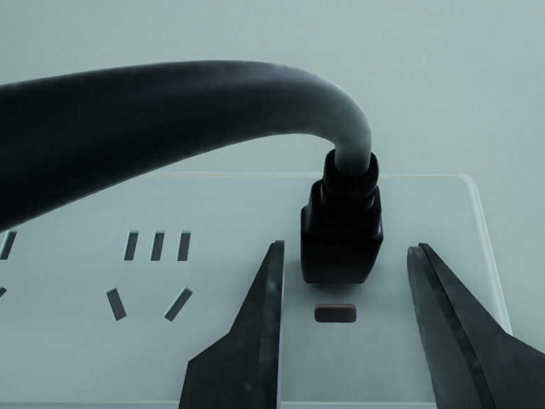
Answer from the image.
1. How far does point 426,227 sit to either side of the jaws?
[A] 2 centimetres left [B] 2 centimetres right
[B] 2 centimetres right
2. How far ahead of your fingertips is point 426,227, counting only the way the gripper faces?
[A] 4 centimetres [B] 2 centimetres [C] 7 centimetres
[B] 2 centimetres
